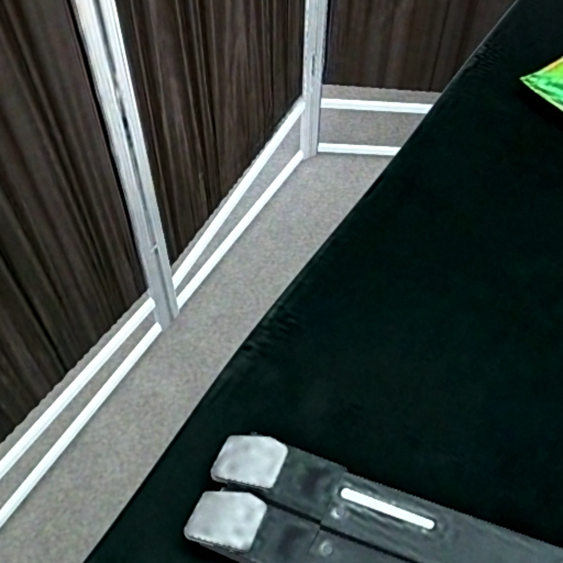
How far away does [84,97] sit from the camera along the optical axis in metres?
0.806

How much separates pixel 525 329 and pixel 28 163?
1.969ft

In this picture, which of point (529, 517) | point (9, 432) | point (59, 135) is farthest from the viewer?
point (9, 432)

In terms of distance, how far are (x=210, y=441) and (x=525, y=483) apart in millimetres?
163

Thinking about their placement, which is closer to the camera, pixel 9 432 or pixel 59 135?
pixel 59 135

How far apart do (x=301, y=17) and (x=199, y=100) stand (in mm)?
332

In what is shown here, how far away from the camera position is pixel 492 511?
325mm

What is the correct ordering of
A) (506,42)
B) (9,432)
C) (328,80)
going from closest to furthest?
(506,42), (9,432), (328,80)

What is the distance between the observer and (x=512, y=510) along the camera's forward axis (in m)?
0.325

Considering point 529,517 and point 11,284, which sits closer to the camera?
point 529,517

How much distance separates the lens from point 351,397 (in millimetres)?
362

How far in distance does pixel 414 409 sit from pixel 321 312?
0.080 metres

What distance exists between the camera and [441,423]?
35.3 centimetres

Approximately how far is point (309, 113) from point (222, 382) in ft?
3.772

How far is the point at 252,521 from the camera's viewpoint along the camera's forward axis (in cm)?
30.6

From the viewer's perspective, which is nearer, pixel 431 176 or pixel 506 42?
pixel 431 176

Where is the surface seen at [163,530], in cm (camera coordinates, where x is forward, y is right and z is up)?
(31.9, -5.7, -12.1)

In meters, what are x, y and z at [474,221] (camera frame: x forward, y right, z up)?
(0.441, 0.129, 0.040)

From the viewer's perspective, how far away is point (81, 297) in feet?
3.205

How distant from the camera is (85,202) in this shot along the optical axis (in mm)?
893

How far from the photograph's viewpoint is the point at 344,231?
435mm

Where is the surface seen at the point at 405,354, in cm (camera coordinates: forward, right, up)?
(37.9, 7.1, -4.2)

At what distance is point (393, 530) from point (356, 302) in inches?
5.51
